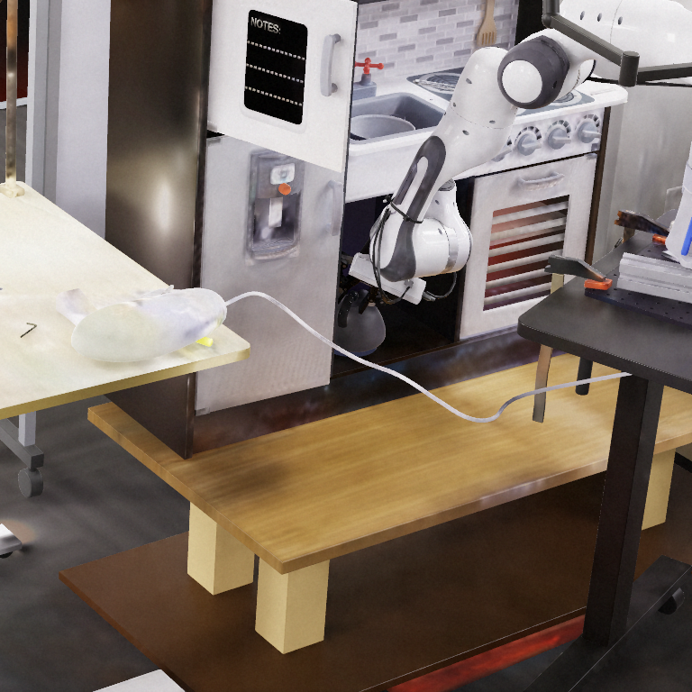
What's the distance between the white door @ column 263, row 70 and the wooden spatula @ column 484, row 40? I'd say 0.85 metres.
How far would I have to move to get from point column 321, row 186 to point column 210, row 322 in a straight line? roughly 0.46 metres
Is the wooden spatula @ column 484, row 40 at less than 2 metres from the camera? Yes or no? no
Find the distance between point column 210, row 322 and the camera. Depth: 3.57 metres.
